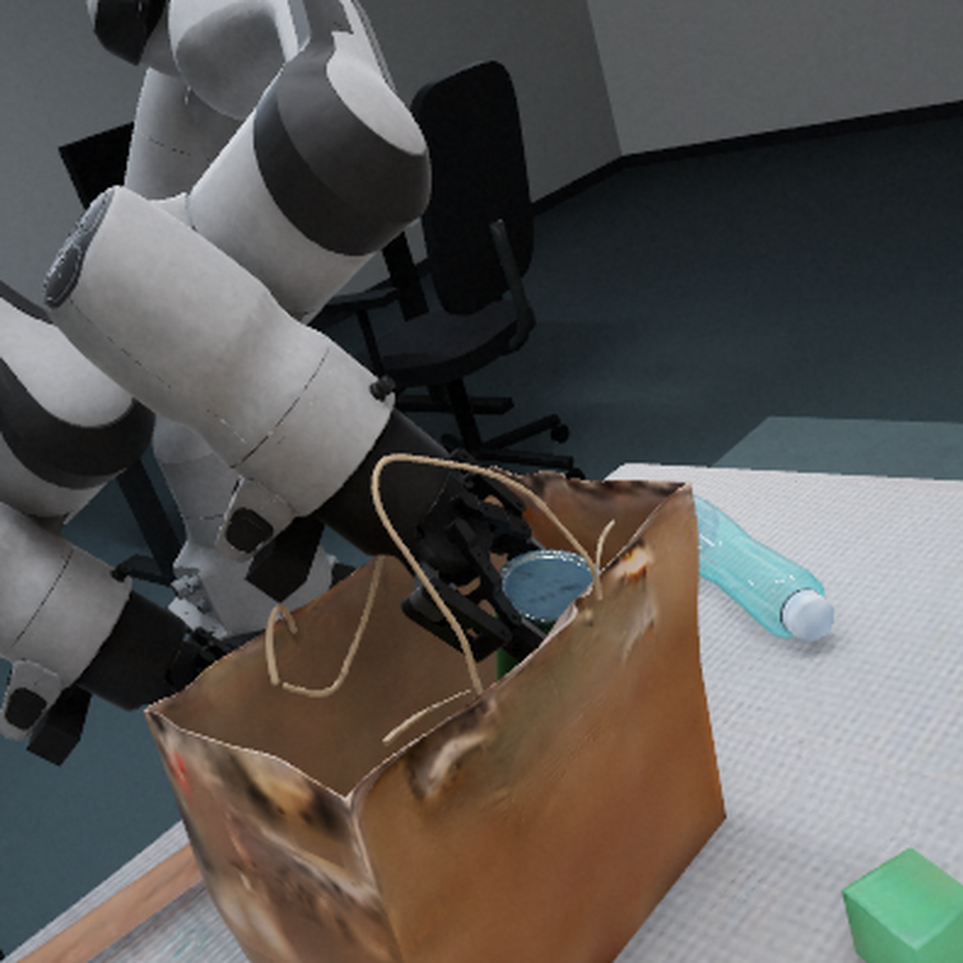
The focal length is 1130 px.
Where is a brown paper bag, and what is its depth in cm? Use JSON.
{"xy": [547, 827], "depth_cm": 60.6}
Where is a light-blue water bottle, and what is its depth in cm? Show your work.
Location: (764, 583)
Edges: (724, 590), (762, 543)
Apparent size = √((762 − 724)² + (590 − 543)²) = 60 px
Physical size ≈ 5.2 cm
Depth = focal length × physical size / apparent size = 1130 × 5.2 / 60 = 97.9 cm
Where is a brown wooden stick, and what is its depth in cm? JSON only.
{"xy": [108, 915], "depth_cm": 83.8}
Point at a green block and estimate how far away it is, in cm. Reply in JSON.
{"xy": [922, 949], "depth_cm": 58.6}
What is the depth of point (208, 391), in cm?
55.8
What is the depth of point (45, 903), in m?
2.159
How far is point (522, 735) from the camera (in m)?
0.573
